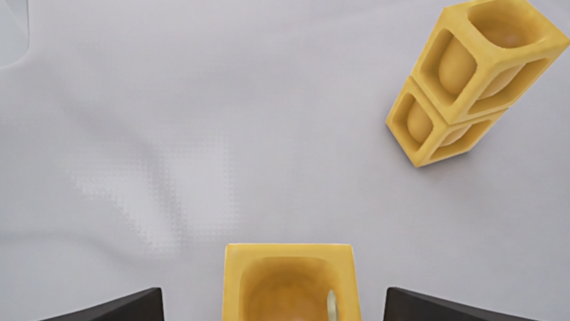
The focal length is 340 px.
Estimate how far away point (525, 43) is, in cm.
17.2
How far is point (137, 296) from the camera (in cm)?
8.6
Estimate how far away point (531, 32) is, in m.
0.171
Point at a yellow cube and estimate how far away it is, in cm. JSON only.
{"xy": [482, 55], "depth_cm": 16.0}
